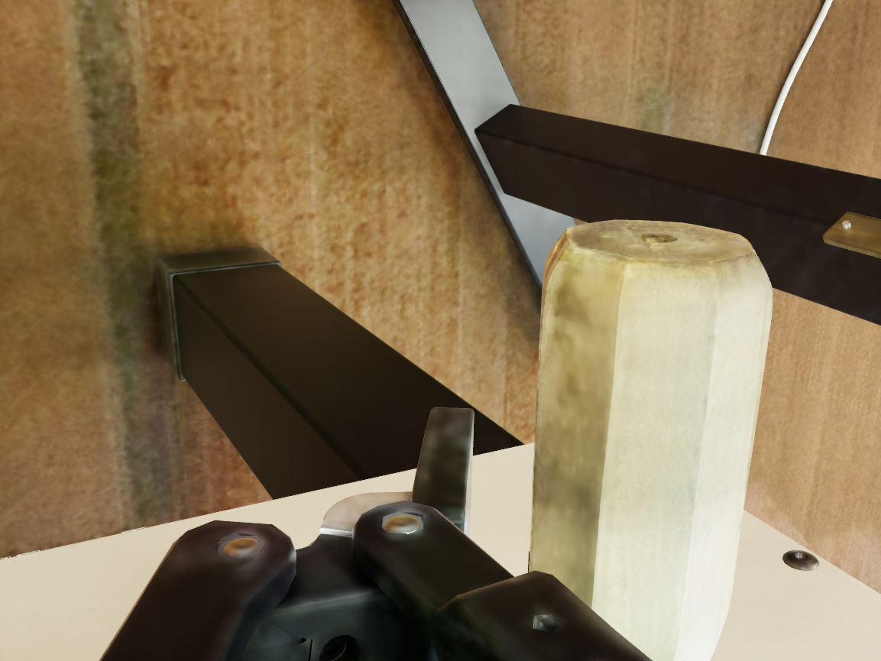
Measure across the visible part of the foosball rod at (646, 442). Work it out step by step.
Physical size: about 3.5 cm
Endpoints: (534, 428), (751, 456)
Size in the image = sqrt((751 - 534)^2 + (456 - 428)^2) = 219 px
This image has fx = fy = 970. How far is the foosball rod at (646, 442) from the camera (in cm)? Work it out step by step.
Depth = focal length * physical size / size in the image = 970 * 3.5 / 219 = 15.5 cm
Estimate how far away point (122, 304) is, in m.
0.92
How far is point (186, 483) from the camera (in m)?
1.01
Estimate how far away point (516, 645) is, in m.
0.09
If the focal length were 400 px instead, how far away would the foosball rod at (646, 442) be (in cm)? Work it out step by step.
Depth = focal length * physical size / size in the image = 400 * 3.5 / 219 = 6.4 cm
